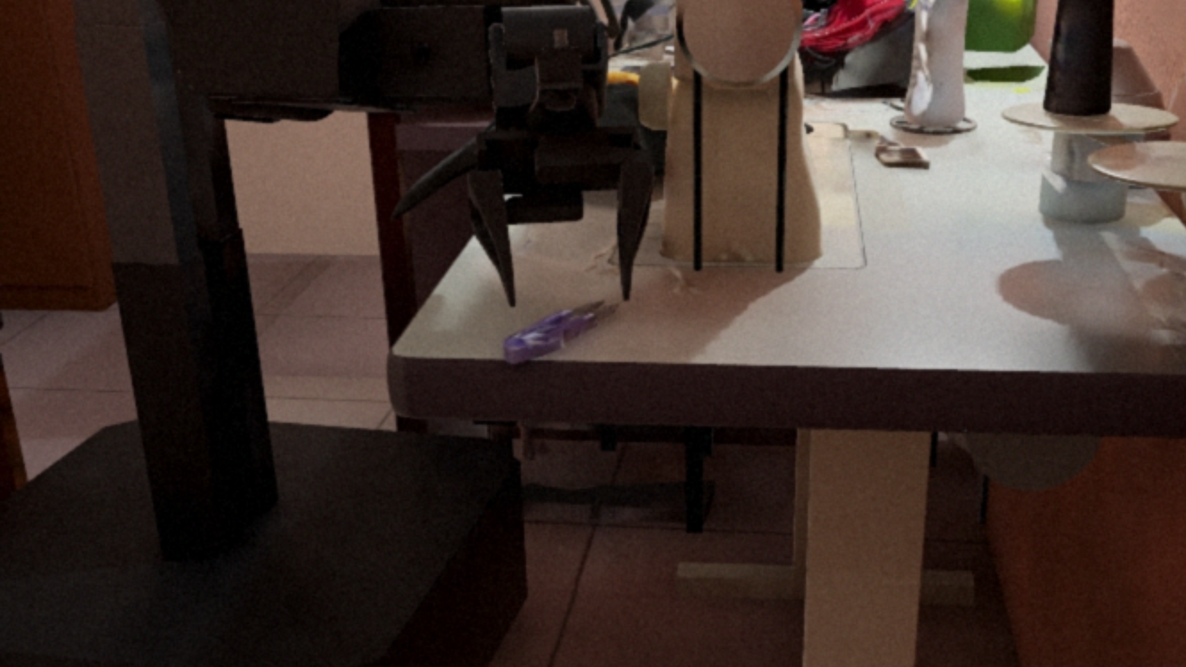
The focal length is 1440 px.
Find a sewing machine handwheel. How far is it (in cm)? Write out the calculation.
Position in the image: (717, 32)
Opposite edges: (676, 19), (802, 19)
Apparent size = 802 − 676 = 126 px
Physical size ≈ 7.8 cm
Distance from the camera = focal length × physical size ÷ apparent size = 1440 × 7.8 ÷ 126 = 89.1 cm
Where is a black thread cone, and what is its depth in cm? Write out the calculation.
Position in the image: (1076, 22)
Opposite edges: (1054, 28), (1112, 32)
Apparent size = √((1112 − 1054)² + (32 − 28)²) = 58 px
Physical size ≈ 3.9 cm
Distance from the camera = focal length × physical size ÷ apparent size = 1440 × 3.9 ÷ 58 = 96.8 cm
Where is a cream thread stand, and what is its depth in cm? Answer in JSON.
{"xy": [1169, 159], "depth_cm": 89.5}
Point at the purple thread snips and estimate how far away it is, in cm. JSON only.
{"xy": [550, 332], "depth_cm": 86.4}
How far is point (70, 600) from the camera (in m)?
1.58
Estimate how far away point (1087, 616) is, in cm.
148.8
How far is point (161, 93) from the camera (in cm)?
147.0
